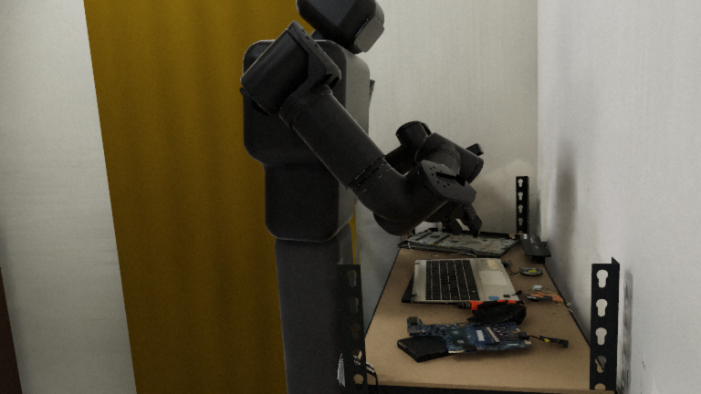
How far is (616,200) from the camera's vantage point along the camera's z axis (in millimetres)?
685

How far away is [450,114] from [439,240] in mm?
386

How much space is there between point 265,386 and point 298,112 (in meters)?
1.266

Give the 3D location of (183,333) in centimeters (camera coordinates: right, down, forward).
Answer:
(-58.4, 47.6, 177.5)

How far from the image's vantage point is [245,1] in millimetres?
1559

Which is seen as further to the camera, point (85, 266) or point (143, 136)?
point (85, 266)

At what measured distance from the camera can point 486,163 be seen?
153.0 cm

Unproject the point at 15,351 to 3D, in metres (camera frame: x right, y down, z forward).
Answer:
(-1.277, 0.590, 1.943)

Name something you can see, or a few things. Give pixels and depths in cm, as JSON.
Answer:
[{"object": "silver laptop keyboard assembly", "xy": [489, 278], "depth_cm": 107.6}, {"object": "black laptop battery", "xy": [535, 252], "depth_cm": 121.5}, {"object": "blue motherboard", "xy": [489, 341], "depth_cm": 78.2}]

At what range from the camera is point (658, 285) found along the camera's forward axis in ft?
1.738

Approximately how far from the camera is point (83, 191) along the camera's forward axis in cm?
178.0

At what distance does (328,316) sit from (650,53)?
741 mm

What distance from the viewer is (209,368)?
70.41 inches

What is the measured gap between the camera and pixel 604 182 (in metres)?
0.747

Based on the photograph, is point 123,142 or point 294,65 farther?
point 123,142

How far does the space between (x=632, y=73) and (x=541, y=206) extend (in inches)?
33.58

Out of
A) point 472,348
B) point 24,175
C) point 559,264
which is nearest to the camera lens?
point 472,348

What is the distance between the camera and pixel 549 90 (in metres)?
1.262
